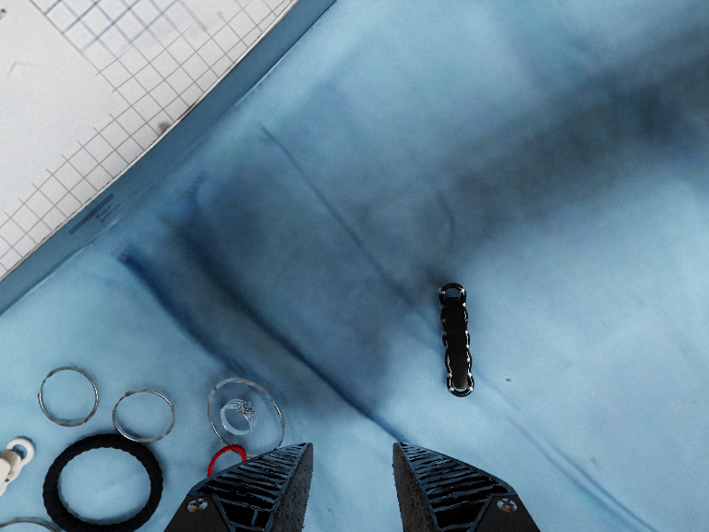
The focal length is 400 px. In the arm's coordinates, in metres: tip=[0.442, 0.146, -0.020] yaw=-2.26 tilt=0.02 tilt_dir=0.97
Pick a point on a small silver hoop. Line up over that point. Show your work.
Small silver hoop: at (61, 368)
Going straight down, the gripper lands at: (354, 420)
Offset right in the image ≈ -0.144 m
Offset up in the image ≈ 0.021 m
Image right, in the arm's axes = (cos(yaw), sin(yaw)) = (cos(-2.26), sin(-2.26)) = (-0.636, -0.772)
Image up, in the arm's axes = (-sin(yaw), cos(yaw)) = (0.772, -0.636)
Move = offset right × image right + offset up × image up = -0.144 × (-0.636, -0.772) + 0.021 × (0.772, -0.636) = (0.108, 0.098) m
Goal = tip + move = (0.442, 0.146) + (0.108, 0.098) = (0.550, 0.244) m
Length of the move = √(0.108² + 0.098²) = 0.146 m
Lined up already (within 0.02 m)? 0.146 ≥ 0.02, so no
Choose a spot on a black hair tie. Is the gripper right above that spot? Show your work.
Black hair tie: at (67, 455)
Going straight down, the gripper lands at: (354, 420)
Offset right in the image ≈ -0.141 m
Offset up in the image ≈ -0.021 m
Image right, in the arm's axes = (cos(yaw), sin(yaw)) = (cos(-2.26), sin(-2.26)) = (-0.636, -0.772)
Image up, in the arm's axes = (-sin(yaw), cos(yaw)) = (0.772, -0.636)
Move = offset right × image right + offset up × image up = -0.141 × (-0.636, -0.772) + (-0.021) × (0.772, -0.636) = (0.073, 0.122) m
Goal = tip + move = (0.442, 0.146) + (0.073, 0.122) = (0.515, 0.268) m
Length of the move = √(0.073² + 0.122²) = 0.142 m
Lined up (within 0.02 m)? 0.142 ≥ 0.02, so no
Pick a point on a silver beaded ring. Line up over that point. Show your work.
Silver beaded ring: at (250, 423)
Going straight down, the gripper lands at: (354, 420)
Offset right in the image ≈ -0.053 m
Offset up in the image ≈ -0.008 m
Image right, in the arm's axes = (cos(yaw), sin(yaw)) = (cos(-2.26), sin(-2.26)) = (-0.636, -0.772)
Image up, in the arm's axes = (-sin(yaw), cos(yaw)) = (0.772, -0.636)
Move = offset right × image right + offset up × image up = -0.053 × (-0.636, -0.772) + (-0.008) × (0.772, -0.636) = (0.028, 0.046) m
Goal = tip + move = (0.442, 0.146) + (0.028, 0.046) = (0.470, 0.192) m
Length of the move = √(0.028² + 0.046²) = 0.054 m
Lined up already (within 0.02 m)? 0.054 ≥ 0.02, so no
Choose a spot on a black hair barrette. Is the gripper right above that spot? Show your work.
Black hair barrette: at (458, 350)
Going straight down, the gripper lands at: (354, 420)
Offset right in the image ≈ 0.050 m
Offset up in the image ≈ 0.031 m
Image right, in the arm's axes = (cos(yaw), sin(yaw)) = (cos(-2.26), sin(-2.26)) = (-0.636, -0.772)
Image up, in the arm's axes = (-sin(yaw), cos(yaw)) = (0.772, -0.636)
Move = offset right × image right + offset up × image up = 0.050 × (-0.636, -0.772) + 0.031 × (0.772, -0.636) = (-0.008, -0.058) m
Goal = tip + move = (0.442, 0.146) + (-0.008, -0.058) = (0.434, 0.088) m
Length of the move = √((-0.008)² + (-0.058)²) = 0.059 m
Lined up (within 0.02 m)? 0.059 ≥ 0.02, so no
